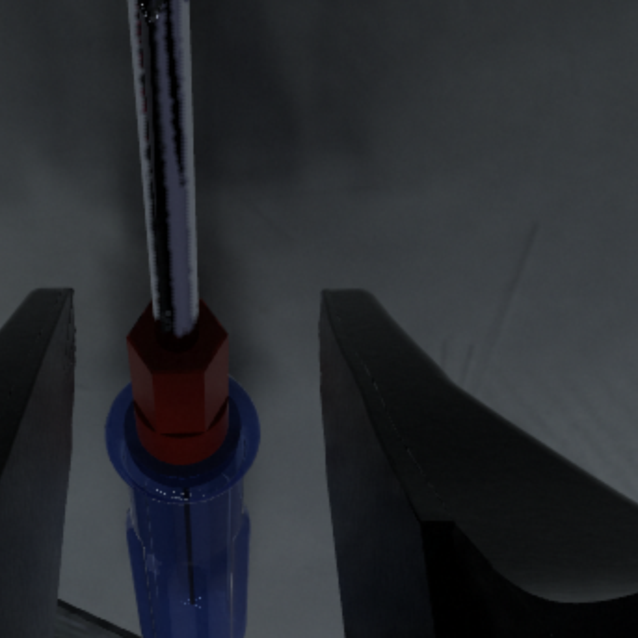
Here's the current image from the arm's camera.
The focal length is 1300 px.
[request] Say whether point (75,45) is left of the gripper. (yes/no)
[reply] yes
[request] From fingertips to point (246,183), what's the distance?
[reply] 24 mm
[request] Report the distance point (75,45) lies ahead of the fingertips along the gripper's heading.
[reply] 22 mm
